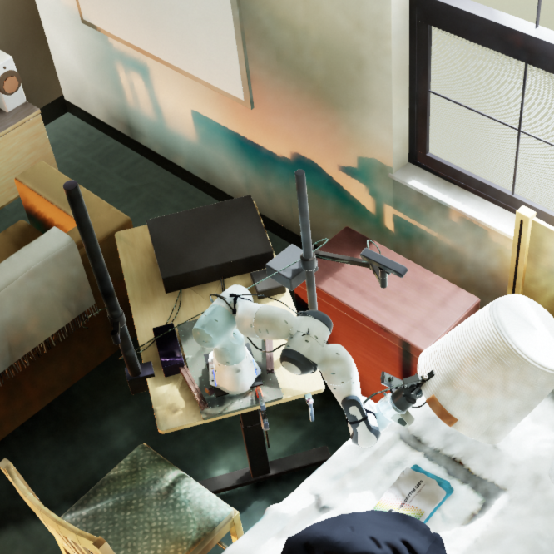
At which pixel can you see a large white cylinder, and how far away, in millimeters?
(491, 376), 3145 millimeters

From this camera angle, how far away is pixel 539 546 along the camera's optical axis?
3.138m

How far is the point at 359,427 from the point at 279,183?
1.957 m

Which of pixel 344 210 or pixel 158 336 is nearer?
pixel 158 336

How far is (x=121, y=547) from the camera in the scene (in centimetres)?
328.1

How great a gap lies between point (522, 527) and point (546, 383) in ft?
1.554

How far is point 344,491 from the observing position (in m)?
3.344

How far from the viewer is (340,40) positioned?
3981 mm

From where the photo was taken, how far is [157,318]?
377.2cm

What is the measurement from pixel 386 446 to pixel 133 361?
935 mm

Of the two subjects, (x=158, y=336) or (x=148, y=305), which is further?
(x=148, y=305)

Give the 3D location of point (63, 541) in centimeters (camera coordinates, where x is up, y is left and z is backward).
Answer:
(-83.5, 67.3, -312.3)

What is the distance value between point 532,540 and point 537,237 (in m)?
1.148

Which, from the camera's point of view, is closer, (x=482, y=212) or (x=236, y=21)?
(x=482, y=212)

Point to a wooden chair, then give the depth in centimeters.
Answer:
(136,542), 328.9 centimeters

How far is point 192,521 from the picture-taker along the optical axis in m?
3.325

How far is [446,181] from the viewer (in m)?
4.168

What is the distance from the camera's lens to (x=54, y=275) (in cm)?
416.7

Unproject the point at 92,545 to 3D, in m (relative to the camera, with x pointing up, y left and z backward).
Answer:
(-0.768, 0.528, -2.837)
